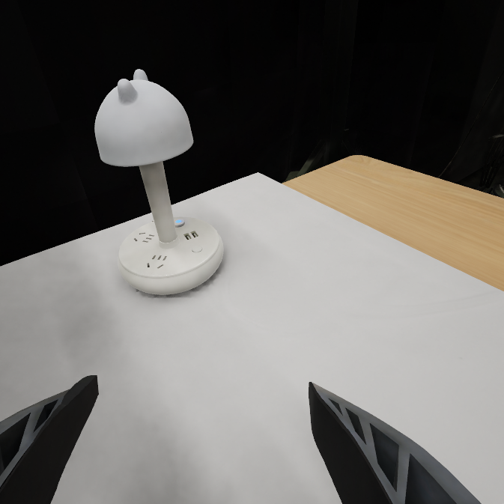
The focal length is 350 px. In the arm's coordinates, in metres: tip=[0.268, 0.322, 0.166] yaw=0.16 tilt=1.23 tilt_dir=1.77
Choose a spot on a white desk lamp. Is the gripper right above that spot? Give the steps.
White desk lamp: pixel (168, 244)
Where the gripper would land: below the image
Gap right in the image ≈ -0.055 m
Gap up in the image ≈ 0.236 m
Image right, in the arm's axes = (cos(yaw), sin(yaw)) = (cos(0.16), sin(0.16)) = (0.987, 0.159)
Image up, in the arm's axes = (-sin(yaw), cos(yaw)) = (-0.159, 0.987)
Move = gap right × image right + gap up × image up = -0.055 × (0.987, 0.159) + 0.236 × (-0.159, 0.987) = (-0.092, 0.224) m
Target = tip + move = (0.268, 0.322) + (-0.092, 0.224) = (0.176, 0.546) m
Length of the move = √((-0.092)² + 0.224²) = 0.242 m
Lined up (within 0.02 m)? 0.242 ≥ 0.02, so no
